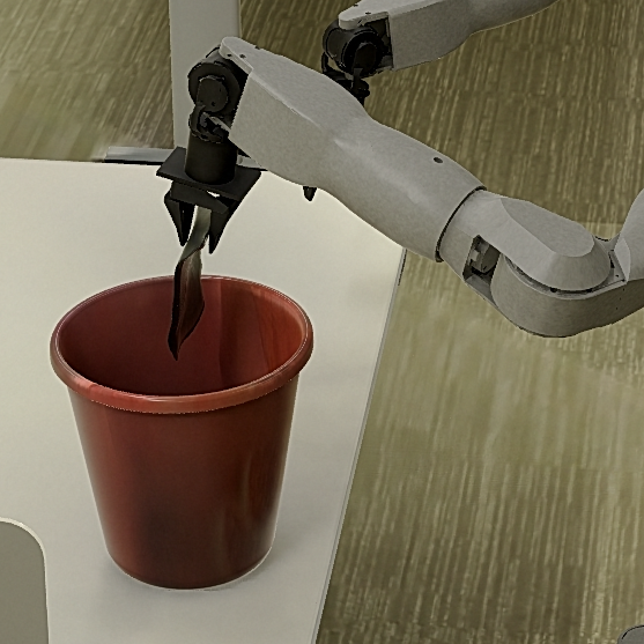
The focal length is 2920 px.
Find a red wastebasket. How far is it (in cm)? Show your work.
Location: (230, 401)
Edge pixels: (71, 407), (287, 451)
Apparent size = √((287 − 71)² + (451 − 407)²) = 220 px
Physical size ≈ 25.7 cm
Distance = focal length × physical size ÷ apparent size = 2920 × 25.7 ÷ 220 = 341.1 cm
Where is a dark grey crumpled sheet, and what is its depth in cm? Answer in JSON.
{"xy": [185, 279], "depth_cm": 334.1}
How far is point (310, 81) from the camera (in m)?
3.150
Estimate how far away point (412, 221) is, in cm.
306.1
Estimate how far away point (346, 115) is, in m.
3.120
